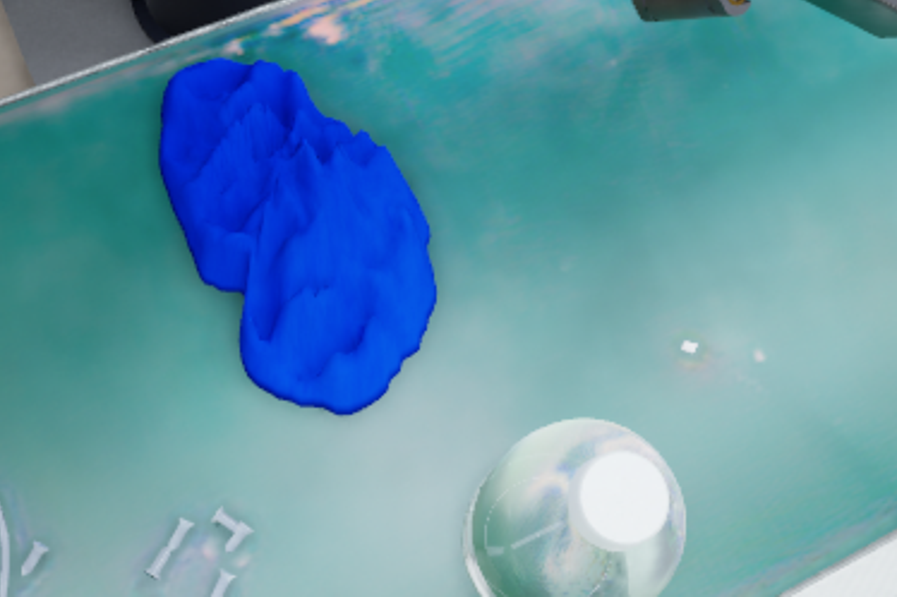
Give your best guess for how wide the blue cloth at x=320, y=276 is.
The real width of the blue cloth at x=320, y=276 is roughly 4.6 in.
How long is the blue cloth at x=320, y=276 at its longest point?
At full length, the blue cloth at x=320, y=276 measures close to 8.1 in.
